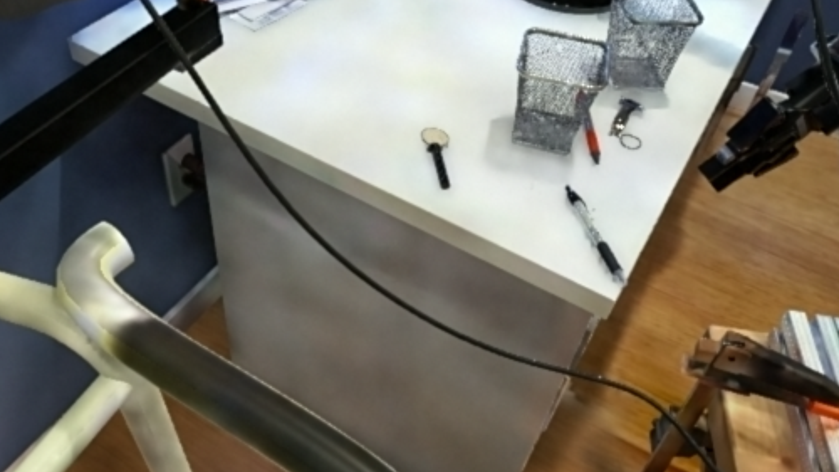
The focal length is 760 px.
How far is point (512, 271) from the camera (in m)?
0.791
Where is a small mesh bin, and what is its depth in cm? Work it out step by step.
Location: (552, 141)
Endpoints: (543, 150), (570, 33)
Size in the image = sqrt((570 - 543)^2 + (150 - 33)^2) = 120 px
Physical size: about 13.5 cm
Distance = focal length * physical size / size in the image = 760 * 13.5 / 120 = 85.5 cm
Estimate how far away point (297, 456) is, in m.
0.273
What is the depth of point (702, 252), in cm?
181.9
